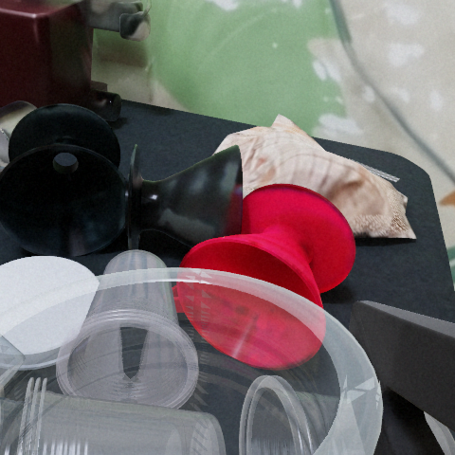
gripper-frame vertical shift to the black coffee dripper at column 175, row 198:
Down by 5.0 cm
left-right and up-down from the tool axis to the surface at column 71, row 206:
Left by 8.1 cm, down by 7.2 cm
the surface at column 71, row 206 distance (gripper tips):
30.8 cm
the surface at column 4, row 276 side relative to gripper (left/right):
Left
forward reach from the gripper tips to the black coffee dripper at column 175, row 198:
23.9 cm
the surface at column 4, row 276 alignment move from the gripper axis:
Left by 11.1 cm, down by 9.6 cm
